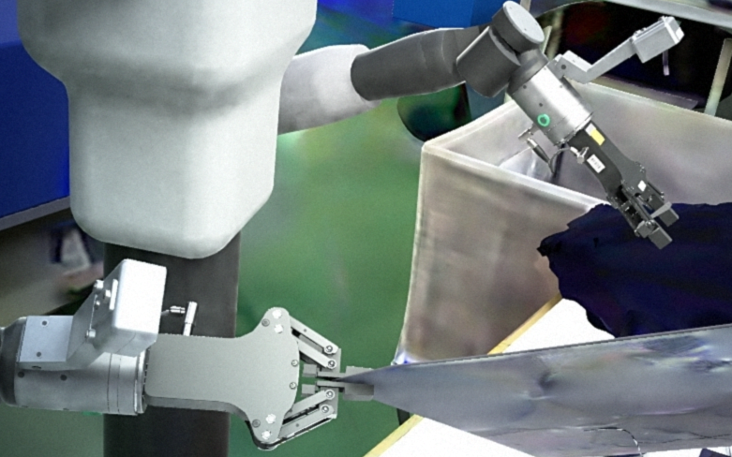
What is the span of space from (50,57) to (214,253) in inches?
8.70

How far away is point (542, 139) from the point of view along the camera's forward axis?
2055 millimetres

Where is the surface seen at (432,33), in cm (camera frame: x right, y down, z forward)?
(7.3, -21.4, 114.0)

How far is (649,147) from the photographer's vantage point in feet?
6.711

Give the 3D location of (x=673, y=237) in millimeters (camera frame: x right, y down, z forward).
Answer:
(400, 12, 1344)

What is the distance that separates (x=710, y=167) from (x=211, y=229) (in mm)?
1347

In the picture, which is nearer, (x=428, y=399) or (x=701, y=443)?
(x=428, y=399)

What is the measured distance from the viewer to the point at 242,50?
0.822 m

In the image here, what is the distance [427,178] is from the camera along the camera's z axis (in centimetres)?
166.0

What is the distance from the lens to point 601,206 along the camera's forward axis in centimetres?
150.8

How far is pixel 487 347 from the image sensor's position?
1691 millimetres

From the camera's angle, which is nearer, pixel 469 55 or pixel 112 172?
pixel 112 172

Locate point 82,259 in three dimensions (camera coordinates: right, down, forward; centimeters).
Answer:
(-68.2, 7.6, 254.1)

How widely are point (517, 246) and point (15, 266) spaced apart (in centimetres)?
136.7

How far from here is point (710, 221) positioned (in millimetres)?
1379

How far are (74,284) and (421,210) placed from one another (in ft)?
3.507

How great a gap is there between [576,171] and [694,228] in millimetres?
785

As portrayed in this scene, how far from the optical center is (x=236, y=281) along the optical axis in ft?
3.380

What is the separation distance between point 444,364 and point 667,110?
1517mm

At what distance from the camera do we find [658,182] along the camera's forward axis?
2.055 m

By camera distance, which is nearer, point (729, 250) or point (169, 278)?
point (169, 278)

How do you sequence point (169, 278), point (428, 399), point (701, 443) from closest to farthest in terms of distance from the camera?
point (428, 399)
point (701, 443)
point (169, 278)

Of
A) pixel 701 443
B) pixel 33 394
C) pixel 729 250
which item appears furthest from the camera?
pixel 729 250
